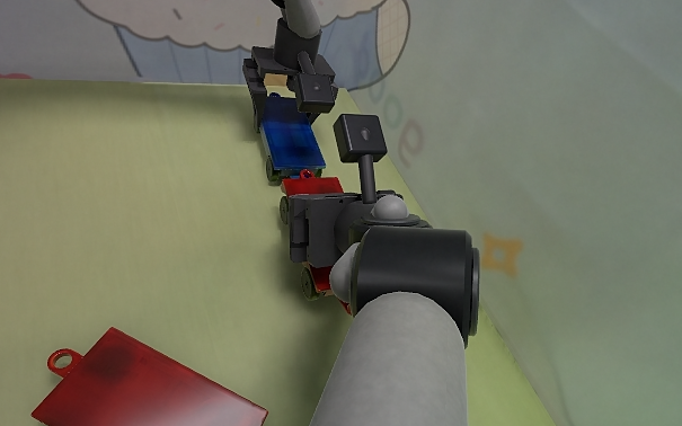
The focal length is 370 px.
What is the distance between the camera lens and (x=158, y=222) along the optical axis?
435 millimetres

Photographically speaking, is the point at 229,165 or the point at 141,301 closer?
the point at 141,301

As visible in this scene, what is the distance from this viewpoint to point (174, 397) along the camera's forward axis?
0.30 m

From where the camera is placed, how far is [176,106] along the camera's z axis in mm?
562

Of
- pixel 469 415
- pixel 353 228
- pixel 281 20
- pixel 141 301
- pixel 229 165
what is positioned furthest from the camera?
pixel 229 165

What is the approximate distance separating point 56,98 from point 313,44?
13.89 inches

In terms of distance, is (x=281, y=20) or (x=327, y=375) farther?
(x=281, y=20)

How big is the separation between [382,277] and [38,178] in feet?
1.45

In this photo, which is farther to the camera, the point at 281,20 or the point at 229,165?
the point at 229,165

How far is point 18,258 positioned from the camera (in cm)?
36.6

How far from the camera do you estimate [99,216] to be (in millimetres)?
418

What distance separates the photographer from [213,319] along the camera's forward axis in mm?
387

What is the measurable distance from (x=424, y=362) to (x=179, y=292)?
0.33 m

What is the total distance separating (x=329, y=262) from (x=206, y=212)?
198 millimetres

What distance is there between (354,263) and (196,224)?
0.31 m

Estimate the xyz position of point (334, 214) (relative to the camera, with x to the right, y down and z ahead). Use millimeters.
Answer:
(-6, 2, 349)

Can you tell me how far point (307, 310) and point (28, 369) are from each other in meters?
0.25

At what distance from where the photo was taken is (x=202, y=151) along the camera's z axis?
523 millimetres

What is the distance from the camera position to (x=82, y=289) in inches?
14.44

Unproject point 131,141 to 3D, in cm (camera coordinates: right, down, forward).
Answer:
(-27.8, -9.5, 49.6)

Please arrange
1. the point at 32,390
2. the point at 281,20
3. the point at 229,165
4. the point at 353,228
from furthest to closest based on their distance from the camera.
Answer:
the point at 229,165
the point at 281,20
the point at 32,390
the point at 353,228

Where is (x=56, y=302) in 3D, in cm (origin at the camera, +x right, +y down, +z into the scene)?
(-26.8, 8.5, 35.3)

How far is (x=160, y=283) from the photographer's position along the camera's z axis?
393 mm
